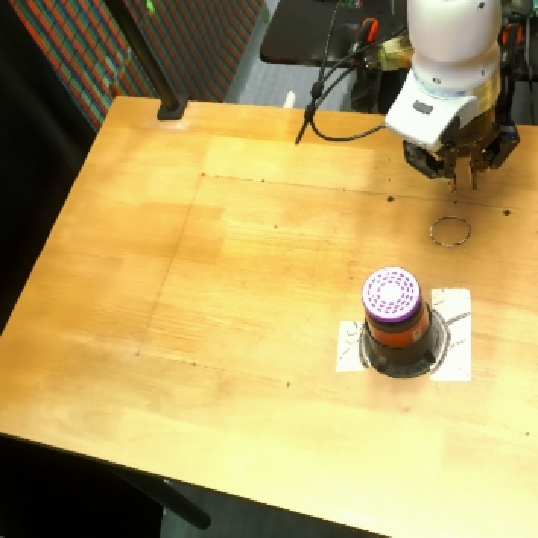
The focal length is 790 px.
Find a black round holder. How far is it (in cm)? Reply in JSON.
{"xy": [441, 360], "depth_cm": 97.4}
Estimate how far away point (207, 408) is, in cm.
102.5
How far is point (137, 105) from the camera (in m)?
1.35
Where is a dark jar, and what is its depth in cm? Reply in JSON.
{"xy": [380, 333], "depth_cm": 91.6}
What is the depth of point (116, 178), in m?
1.28
